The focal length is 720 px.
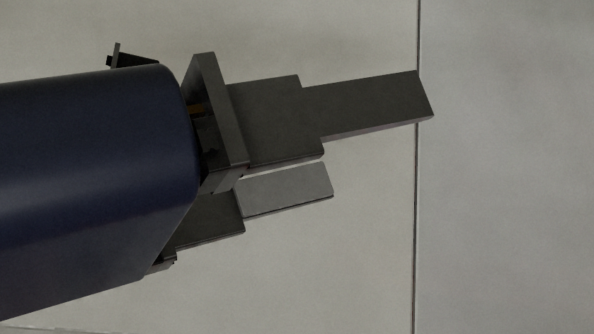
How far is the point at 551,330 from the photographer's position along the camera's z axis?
1.644ft

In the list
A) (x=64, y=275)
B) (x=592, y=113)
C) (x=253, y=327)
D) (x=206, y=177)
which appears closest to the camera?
(x=206, y=177)

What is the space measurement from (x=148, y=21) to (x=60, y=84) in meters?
0.393

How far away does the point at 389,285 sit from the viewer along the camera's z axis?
0.510 metres

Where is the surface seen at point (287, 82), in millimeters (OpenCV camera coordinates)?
(-3, -29, 244)

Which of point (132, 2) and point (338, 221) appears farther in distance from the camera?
point (132, 2)

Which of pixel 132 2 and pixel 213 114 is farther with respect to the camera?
pixel 132 2

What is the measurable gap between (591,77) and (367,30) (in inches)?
6.97

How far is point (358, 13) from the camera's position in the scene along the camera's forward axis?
57.8cm

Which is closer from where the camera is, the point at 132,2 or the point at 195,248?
the point at 195,248

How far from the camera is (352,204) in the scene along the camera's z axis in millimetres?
528

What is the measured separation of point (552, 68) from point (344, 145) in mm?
175

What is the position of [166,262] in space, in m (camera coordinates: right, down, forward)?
(-0.058, 0.043, 0.320)

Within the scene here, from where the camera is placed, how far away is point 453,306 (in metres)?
0.506

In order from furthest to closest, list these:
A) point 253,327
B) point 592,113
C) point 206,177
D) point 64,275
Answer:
point 592,113 > point 253,327 > point 64,275 > point 206,177

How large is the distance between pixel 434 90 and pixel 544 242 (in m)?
0.140

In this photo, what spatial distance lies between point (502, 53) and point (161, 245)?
39.0cm

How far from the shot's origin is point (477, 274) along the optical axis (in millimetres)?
513

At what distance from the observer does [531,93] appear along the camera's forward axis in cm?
55.7

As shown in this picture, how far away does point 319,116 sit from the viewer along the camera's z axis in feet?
0.802

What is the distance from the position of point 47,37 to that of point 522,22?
14.91 inches

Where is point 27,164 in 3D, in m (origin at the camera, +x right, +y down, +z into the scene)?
(-0.069, -0.001, 0.182)

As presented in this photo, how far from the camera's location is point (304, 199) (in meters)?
0.343
